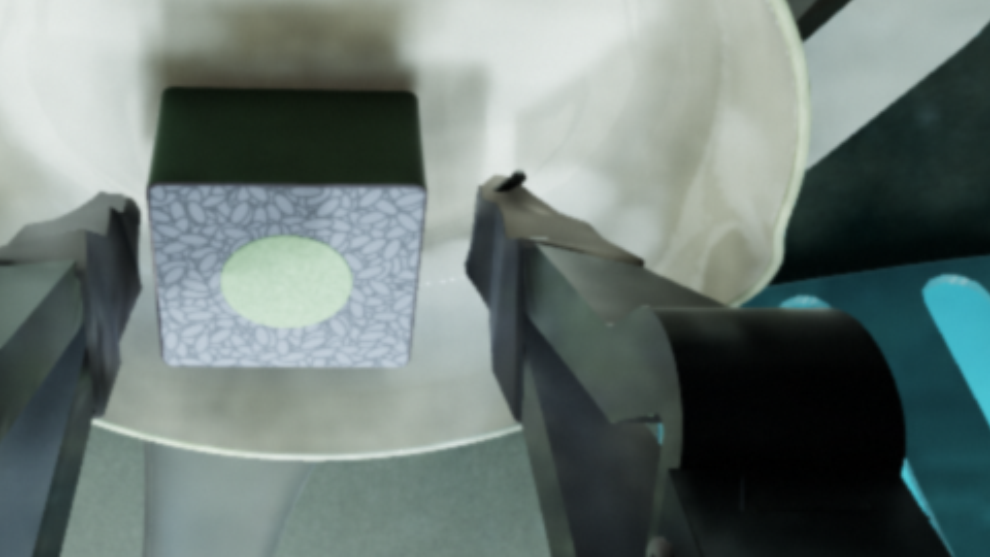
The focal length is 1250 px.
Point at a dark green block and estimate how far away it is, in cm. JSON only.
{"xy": [287, 217], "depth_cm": 16.6}
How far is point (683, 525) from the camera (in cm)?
10.0
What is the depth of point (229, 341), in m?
0.18
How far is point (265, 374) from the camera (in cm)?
20.4
